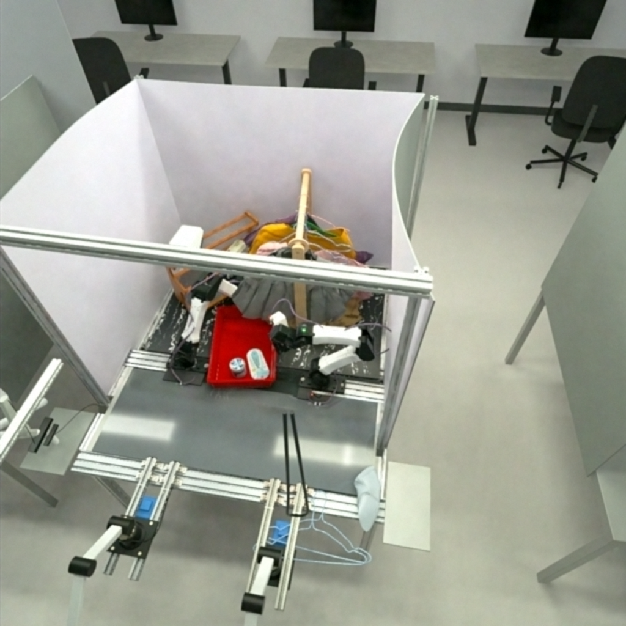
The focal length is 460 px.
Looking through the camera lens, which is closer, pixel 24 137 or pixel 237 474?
pixel 237 474

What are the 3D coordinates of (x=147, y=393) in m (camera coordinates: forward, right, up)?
(2.021, -0.729, -0.354)

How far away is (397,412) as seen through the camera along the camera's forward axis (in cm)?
160.4

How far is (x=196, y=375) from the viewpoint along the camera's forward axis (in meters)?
2.07

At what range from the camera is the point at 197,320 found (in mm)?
1982

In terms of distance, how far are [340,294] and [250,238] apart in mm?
556

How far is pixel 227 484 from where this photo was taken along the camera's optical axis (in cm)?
177.8

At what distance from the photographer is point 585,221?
6.691 ft

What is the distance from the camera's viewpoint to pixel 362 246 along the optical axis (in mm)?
2428

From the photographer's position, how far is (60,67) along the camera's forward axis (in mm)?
1942

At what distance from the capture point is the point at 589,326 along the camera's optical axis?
6.281 ft

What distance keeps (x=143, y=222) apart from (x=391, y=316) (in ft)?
4.11

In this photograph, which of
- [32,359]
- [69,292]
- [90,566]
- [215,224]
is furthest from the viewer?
[215,224]

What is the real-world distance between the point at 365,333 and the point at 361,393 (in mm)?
354

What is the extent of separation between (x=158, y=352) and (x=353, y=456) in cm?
103.2

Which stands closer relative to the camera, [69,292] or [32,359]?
[69,292]

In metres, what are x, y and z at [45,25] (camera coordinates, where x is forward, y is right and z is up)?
(1.821, -1.062, 1.140)
